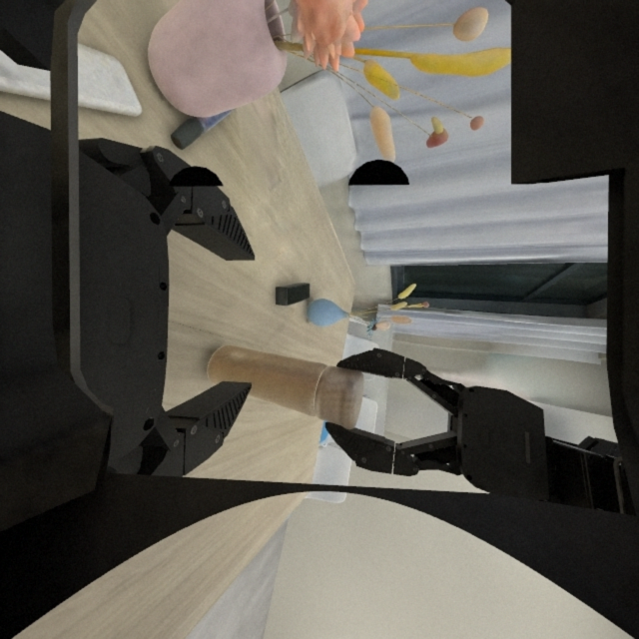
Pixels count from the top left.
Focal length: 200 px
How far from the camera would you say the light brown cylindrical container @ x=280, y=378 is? About 23.9 cm
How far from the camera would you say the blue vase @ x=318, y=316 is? About 57.5 cm
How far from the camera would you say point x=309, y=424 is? About 73.2 cm
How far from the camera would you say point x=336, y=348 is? About 94.7 cm
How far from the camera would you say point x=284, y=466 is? About 59.1 cm
